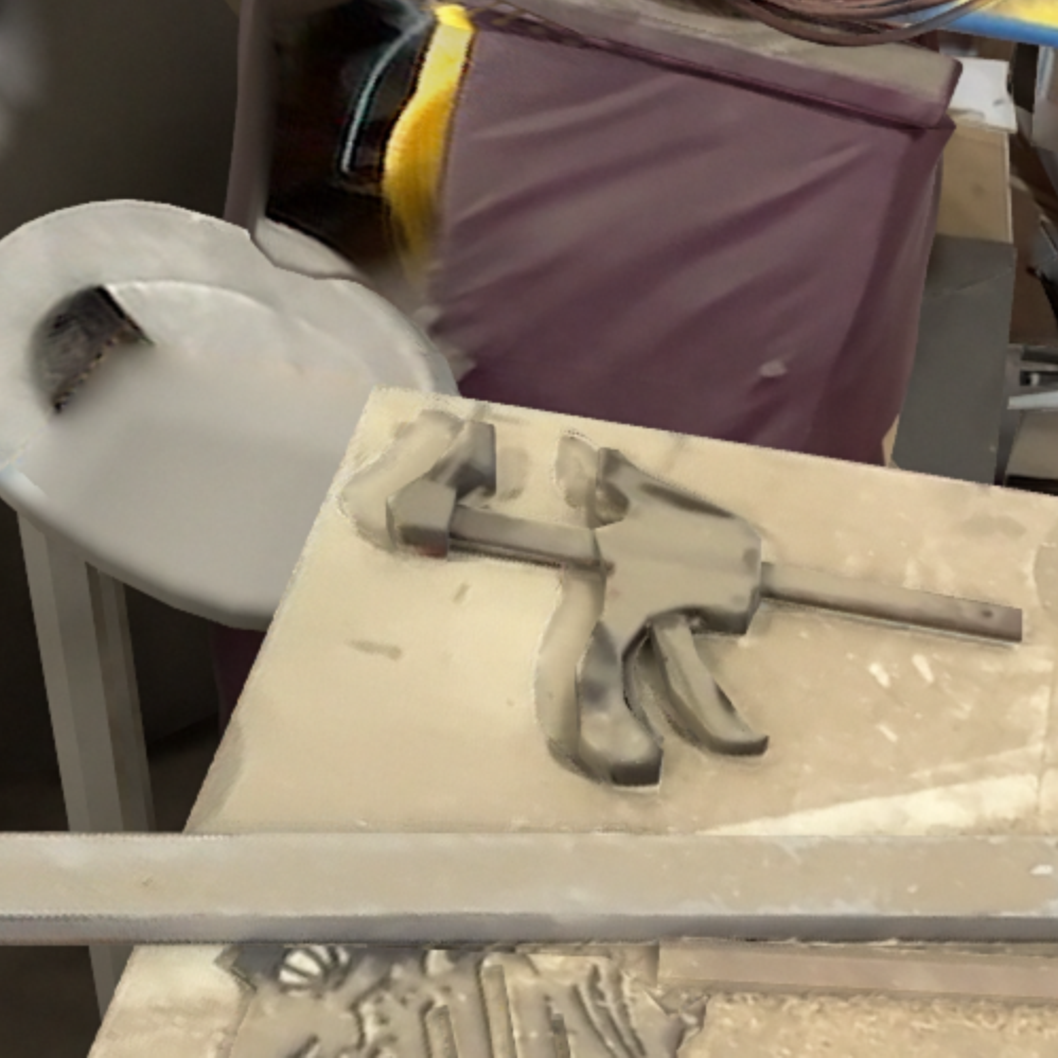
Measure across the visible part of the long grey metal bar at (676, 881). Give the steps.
True size ≈ 4.7 cm
Opposite edges: (676, 835), (676, 937)
Size in pixels = 937 - 835 = 102 px
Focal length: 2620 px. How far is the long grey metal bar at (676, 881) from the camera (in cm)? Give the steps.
Distance from the camera = focal length × true size / size in pixels = 2620 × 4.7 / 102 = 120.7 cm
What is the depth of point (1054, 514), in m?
1.382
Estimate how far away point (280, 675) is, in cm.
126.3
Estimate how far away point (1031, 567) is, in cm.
135.4
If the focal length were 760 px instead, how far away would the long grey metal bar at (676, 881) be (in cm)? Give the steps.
Distance from the camera = focal length × true size / size in pixels = 760 × 4.7 / 102 = 35.0 cm
